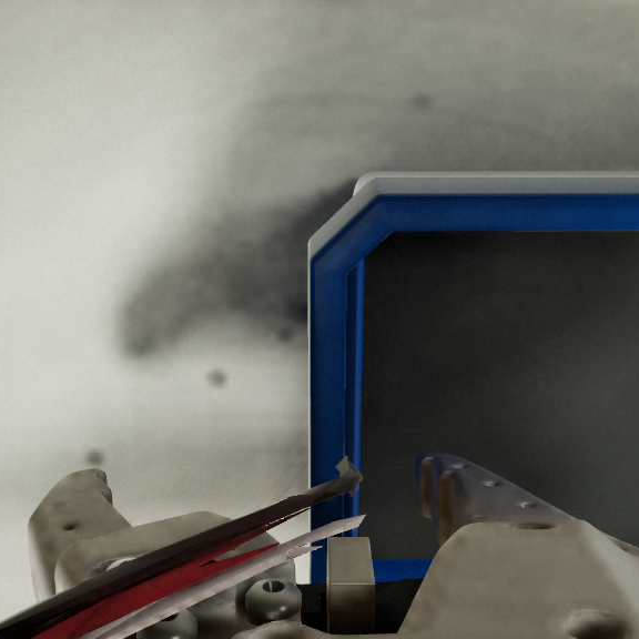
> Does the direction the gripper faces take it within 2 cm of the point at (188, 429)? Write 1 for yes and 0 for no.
0
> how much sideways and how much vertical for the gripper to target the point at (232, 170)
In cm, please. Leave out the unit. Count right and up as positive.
[-1.8, 5.2]
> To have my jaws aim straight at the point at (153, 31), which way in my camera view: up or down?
up
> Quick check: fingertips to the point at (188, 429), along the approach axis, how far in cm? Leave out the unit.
3.9
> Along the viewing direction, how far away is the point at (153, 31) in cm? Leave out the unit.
17.3
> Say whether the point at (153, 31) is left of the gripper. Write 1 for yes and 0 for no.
1
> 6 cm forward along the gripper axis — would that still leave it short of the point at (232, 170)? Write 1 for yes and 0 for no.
0
